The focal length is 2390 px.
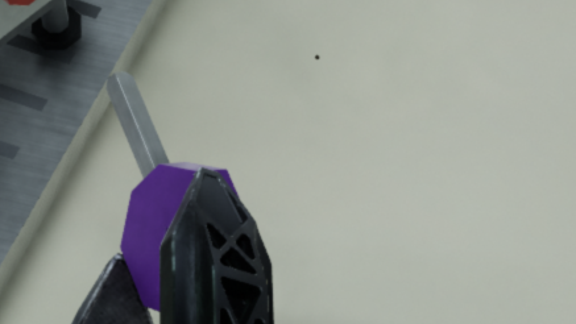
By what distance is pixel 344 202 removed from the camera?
0.757 m

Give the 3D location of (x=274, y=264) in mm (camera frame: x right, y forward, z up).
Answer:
(-4, 744, -32)

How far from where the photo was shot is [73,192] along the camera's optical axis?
75.6 centimetres

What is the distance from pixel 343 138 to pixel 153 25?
77 millimetres

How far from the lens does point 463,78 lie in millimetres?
785

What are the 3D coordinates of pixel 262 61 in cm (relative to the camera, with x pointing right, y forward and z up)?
(-0.8, 78.6, 3.3)

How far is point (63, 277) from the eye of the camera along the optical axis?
739 millimetres

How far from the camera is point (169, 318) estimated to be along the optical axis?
57.4 cm

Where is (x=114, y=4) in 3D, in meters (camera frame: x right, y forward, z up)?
(-0.057, 0.780, 0.051)

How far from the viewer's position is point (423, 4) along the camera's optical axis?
0.801 meters

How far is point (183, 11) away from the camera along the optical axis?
79.7 centimetres

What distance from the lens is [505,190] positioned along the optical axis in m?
0.761

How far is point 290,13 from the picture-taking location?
79.7 centimetres
